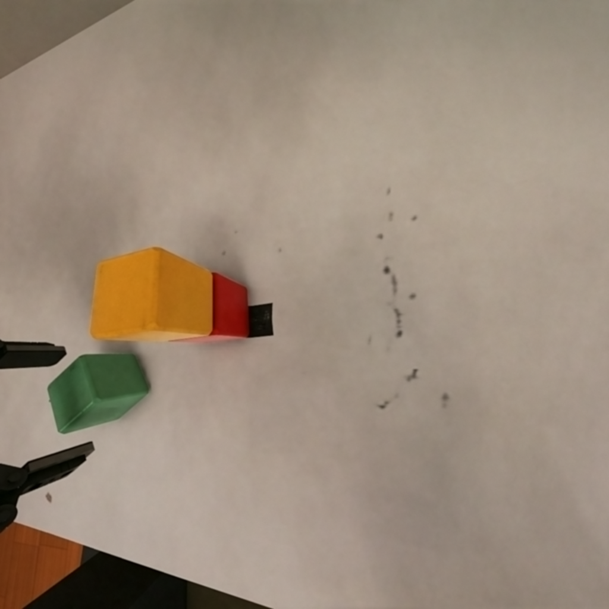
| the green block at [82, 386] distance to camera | 18.9 cm. |
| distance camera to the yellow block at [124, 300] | 12.6 cm. |
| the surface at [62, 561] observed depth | 113.4 cm. |
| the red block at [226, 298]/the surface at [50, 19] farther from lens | The surface at [50, 19]. |
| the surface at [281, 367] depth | 19.3 cm. |
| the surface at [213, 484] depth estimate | 19.1 cm. |
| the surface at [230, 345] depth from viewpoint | 21.1 cm. |
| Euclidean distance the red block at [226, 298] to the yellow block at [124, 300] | 6.6 cm. |
